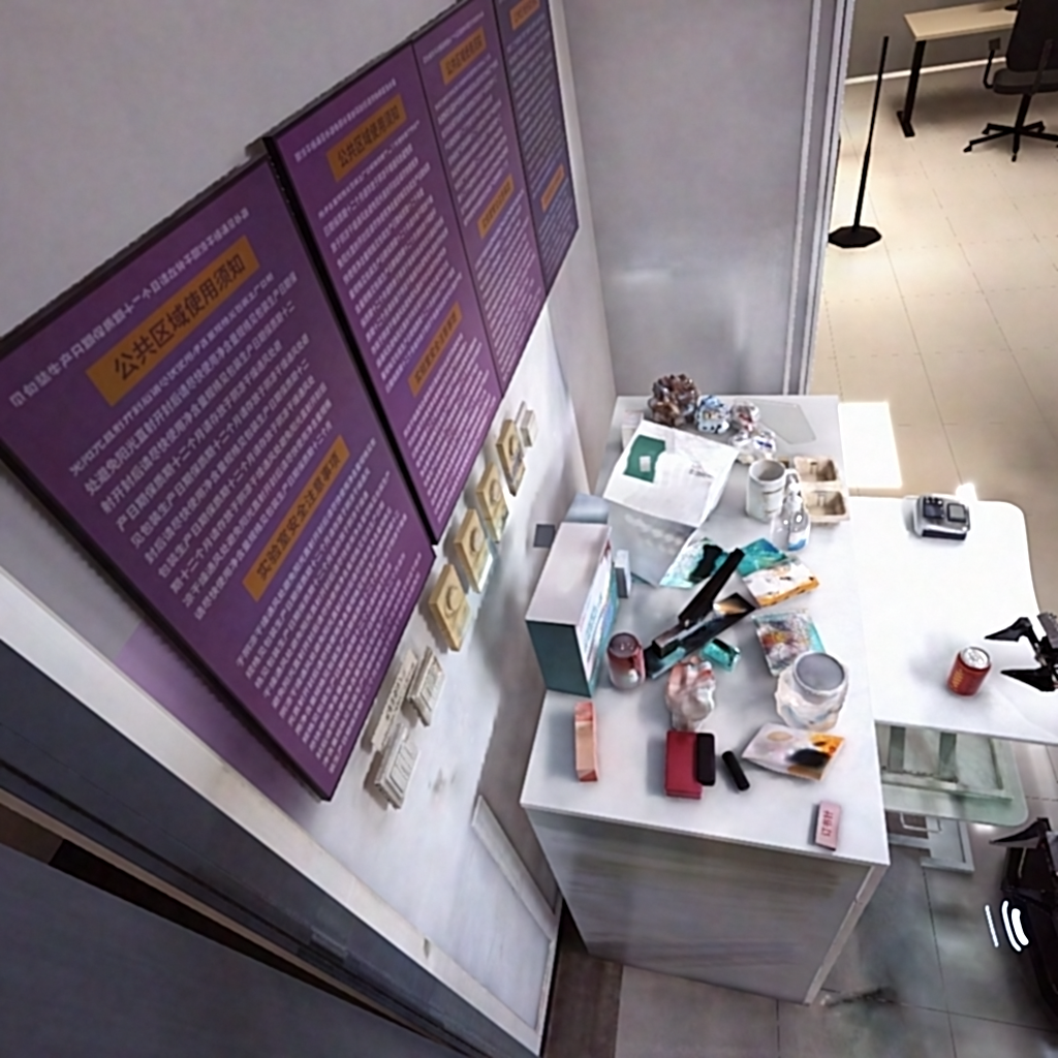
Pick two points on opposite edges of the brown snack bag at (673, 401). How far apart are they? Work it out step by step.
Real size: about 14.3 cm
Opposite edges: (666, 425), (682, 374)
Size in pixels = sqrt((682 - 666)^2 + (425 - 374)^2) = 53 px
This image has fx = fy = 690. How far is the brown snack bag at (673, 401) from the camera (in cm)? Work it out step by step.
Depth = focal length * real size / size in pixels = 690 * 14.3 / 53 = 186.2 cm
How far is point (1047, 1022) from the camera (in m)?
1.720
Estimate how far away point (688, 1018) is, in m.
1.862
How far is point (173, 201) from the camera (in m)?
0.601
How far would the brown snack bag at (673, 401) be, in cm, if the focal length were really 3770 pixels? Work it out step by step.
Depth = focal length * real size / size in pixels = 3770 * 14.3 / 53 = 1017.2 cm
